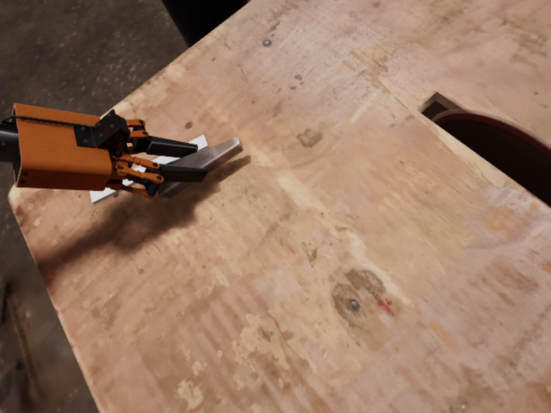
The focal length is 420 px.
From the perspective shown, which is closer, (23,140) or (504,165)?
(23,140)

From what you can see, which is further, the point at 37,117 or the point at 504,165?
the point at 504,165

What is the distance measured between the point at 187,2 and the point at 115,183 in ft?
1.51

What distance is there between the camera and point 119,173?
436 millimetres

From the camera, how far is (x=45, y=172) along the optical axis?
390 mm

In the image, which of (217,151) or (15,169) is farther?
(217,151)

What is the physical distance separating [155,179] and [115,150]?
0.05 metres

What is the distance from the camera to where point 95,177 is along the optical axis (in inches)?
16.61

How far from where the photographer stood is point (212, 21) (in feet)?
2.60

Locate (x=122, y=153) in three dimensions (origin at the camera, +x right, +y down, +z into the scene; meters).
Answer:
(-0.166, -0.058, 0.451)

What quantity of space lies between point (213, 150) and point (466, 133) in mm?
321

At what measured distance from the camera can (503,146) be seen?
48.3cm

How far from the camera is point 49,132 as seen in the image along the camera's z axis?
409mm

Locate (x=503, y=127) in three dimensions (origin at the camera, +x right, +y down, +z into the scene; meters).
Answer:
(0.252, -0.087, 0.460)

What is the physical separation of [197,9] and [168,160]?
0.34 m

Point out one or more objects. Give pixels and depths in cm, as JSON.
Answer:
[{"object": "dark wedge", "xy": [207, 157], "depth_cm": 52.9}]

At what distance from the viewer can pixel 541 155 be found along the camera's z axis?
1.442 ft

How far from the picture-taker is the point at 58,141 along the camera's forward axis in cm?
40.9
